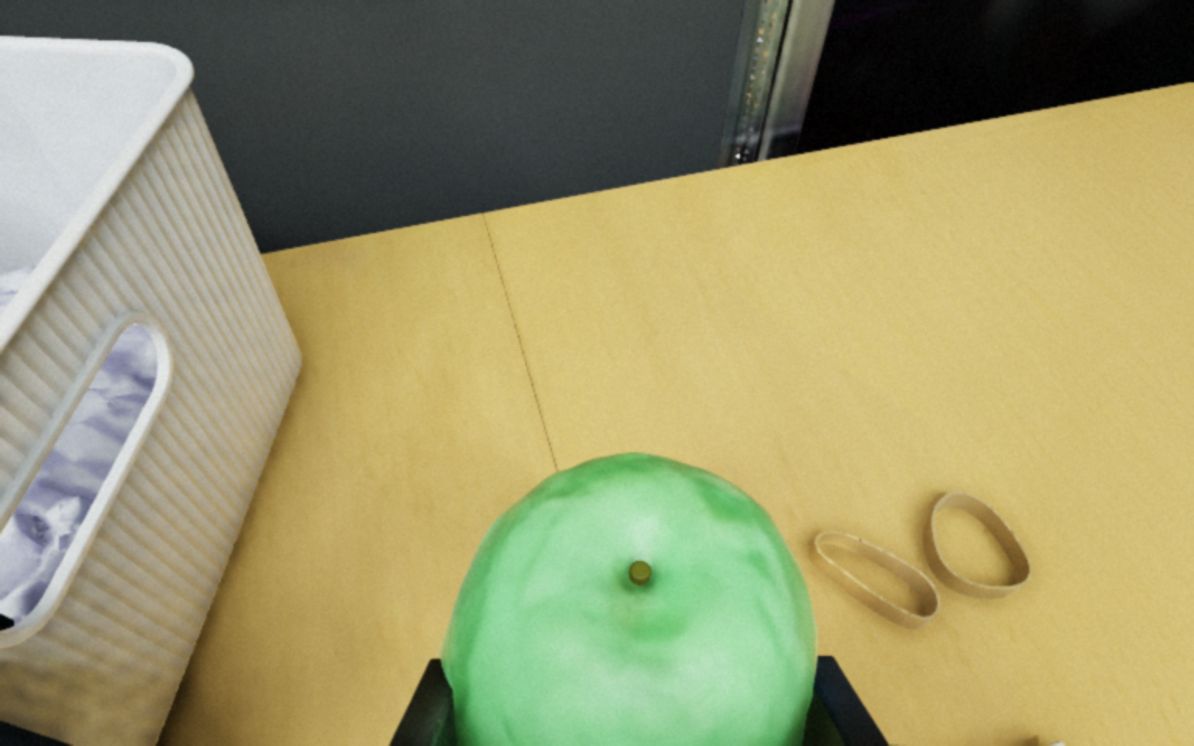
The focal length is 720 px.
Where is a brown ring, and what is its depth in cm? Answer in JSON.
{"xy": [1011, 540], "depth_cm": 31.0}
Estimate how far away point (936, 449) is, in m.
0.349
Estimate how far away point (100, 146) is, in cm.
29.2
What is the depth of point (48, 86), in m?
0.272
